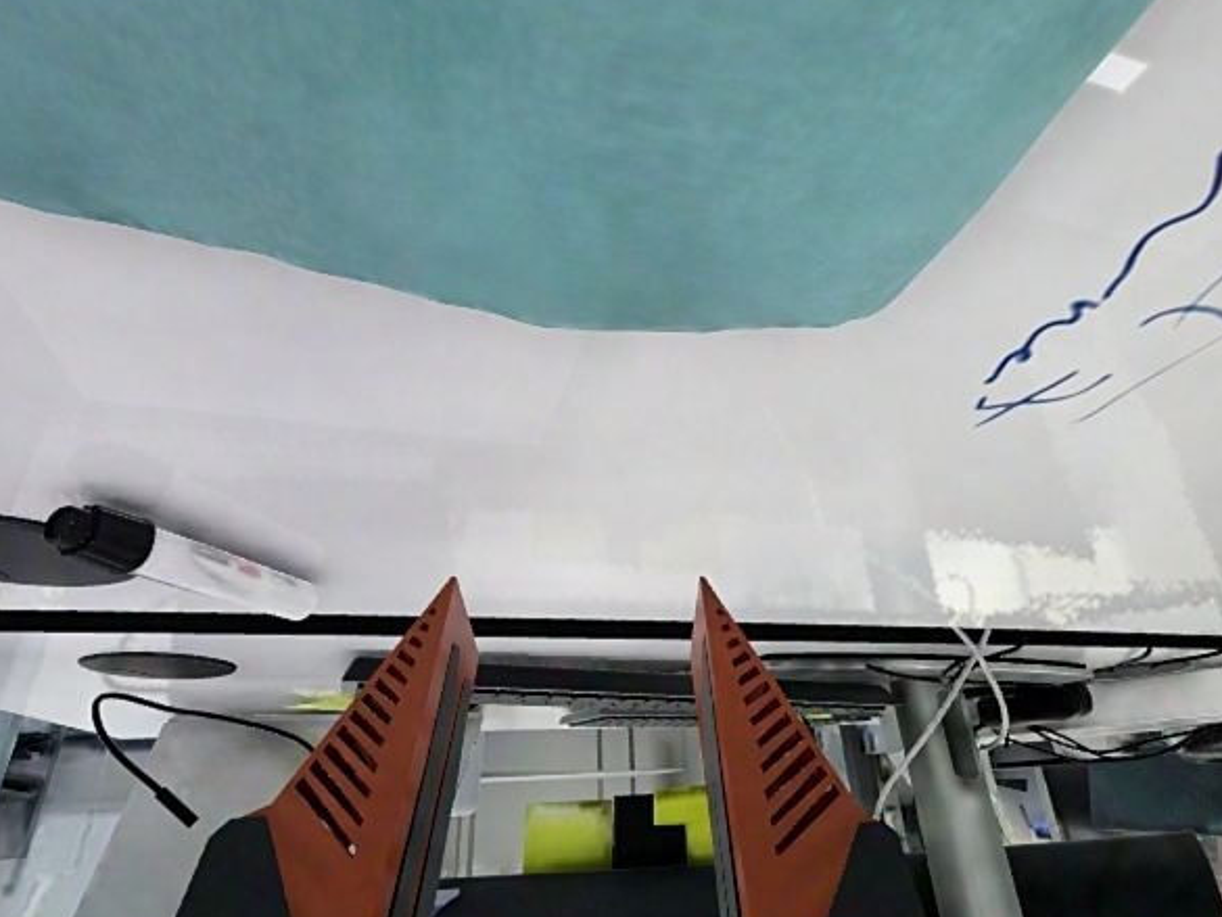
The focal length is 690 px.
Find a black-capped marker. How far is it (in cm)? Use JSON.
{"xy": [155, 552], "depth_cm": 24.9}
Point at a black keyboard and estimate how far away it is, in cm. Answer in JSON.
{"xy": [631, 692], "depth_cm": 49.1}
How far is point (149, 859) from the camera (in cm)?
56.9
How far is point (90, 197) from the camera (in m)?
0.102
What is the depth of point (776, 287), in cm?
11.8
